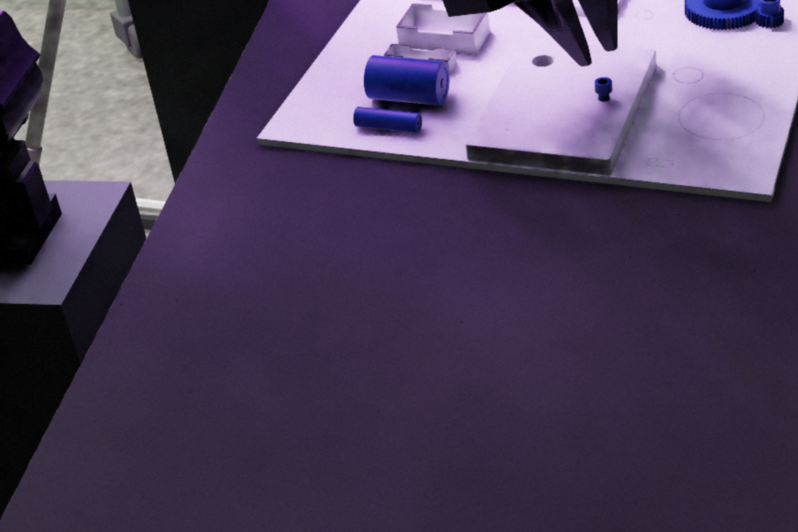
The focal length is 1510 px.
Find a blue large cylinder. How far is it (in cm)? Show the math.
Position in the image: (408, 79)
Endpoints: (364, 76), (449, 83)
Size in pixels = sqrt((449 - 364)^2 + (83 - 76)^2) = 85 px
True size: about 6.6 cm
Distance = focal length * true size / size in pixels = 1510 * 6.6 / 85 = 117.2 cm
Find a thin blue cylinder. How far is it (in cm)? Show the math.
Position in the image: (388, 120)
Endpoints: (353, 116), (421, 123)
Size in pixels = sqrt((421 - 353)^2 + (123 - 116)^2) = 68 px
True size: about 5.2 cm
Distance = focal length * true size / size in pixels = 1510 * 5.2 / 68 = 115.5 cm
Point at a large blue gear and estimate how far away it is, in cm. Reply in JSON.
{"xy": [724, 14], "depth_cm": 119.7}
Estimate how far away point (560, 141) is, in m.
1.066
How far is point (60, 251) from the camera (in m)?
1.050
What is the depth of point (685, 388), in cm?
88.3
